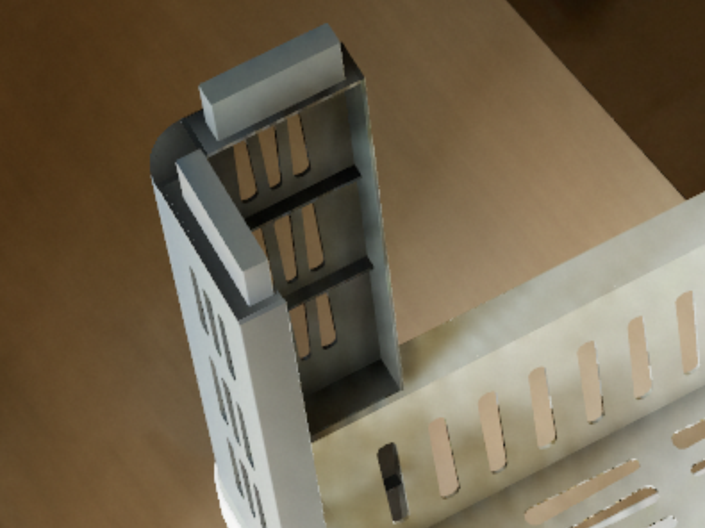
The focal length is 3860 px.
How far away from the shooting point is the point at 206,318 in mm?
1076

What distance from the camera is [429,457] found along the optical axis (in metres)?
1.253

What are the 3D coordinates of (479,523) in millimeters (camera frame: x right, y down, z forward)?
(42, 86, 1283)

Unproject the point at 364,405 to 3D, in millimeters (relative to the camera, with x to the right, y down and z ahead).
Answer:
(4, 45, 1218)

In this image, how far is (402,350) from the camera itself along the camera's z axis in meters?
1.229

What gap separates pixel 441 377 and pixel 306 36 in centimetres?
20.5

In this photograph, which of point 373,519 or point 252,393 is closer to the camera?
point 252,393

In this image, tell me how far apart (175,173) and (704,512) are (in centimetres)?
30.1

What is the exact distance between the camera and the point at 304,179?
1114 millimetres

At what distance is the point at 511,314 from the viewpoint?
123.2 centimetres

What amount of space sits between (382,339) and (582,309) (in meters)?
0.069

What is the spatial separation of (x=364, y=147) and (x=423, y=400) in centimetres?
15.3

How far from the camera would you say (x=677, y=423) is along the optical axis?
1.296m

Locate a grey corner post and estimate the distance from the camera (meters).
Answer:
(195, 211), 1.038 meters

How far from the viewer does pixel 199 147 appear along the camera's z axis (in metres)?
1.054

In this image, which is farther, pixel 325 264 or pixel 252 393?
pixel 325 264

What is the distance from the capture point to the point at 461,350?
4.026 ft

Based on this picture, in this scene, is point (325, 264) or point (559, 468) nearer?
point (325, 264)
